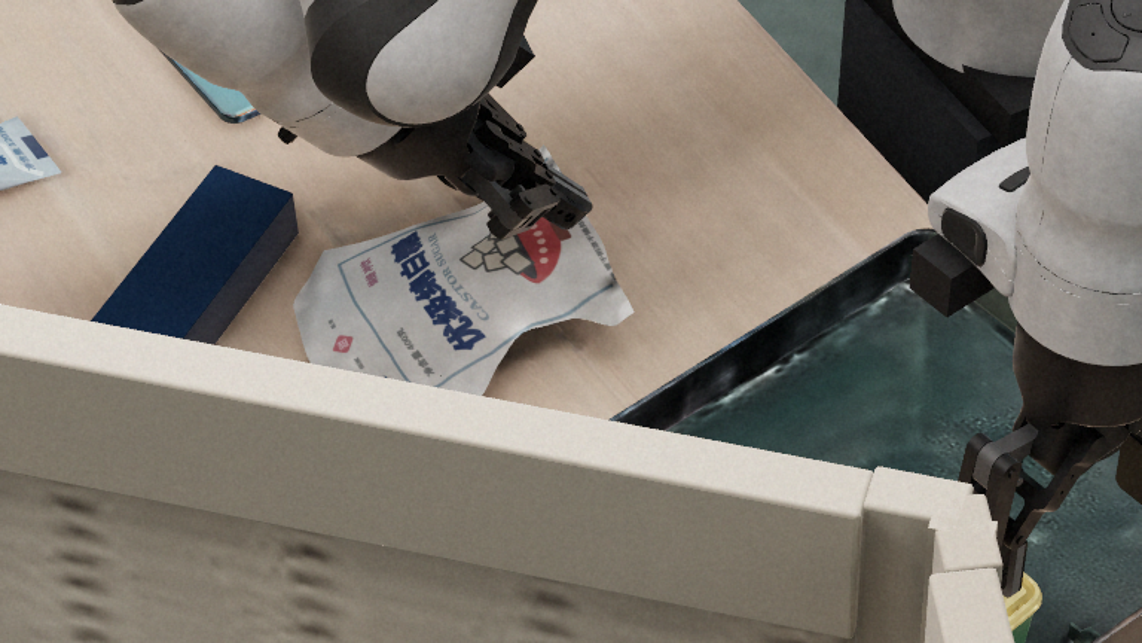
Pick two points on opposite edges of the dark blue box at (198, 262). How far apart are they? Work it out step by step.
Actual span ≈ 6.1 cm
Endpoints: (160, 232), (247, 301)
Apparent span = √((247 - 160)² + (301 - 232)²) = 111 px
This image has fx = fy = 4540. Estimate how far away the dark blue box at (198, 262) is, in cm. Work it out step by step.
Depth = focal length × actual span / apparent span = 4540 × 6.1 / 111 = 249.5 cm
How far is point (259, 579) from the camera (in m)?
1.15
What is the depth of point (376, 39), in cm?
214.9
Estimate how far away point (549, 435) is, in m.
1.08
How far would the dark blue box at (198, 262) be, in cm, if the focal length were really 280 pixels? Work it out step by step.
Depth = focal length × actual span / apparent span = 280 × 6.1 / 111 = 15.4 cm
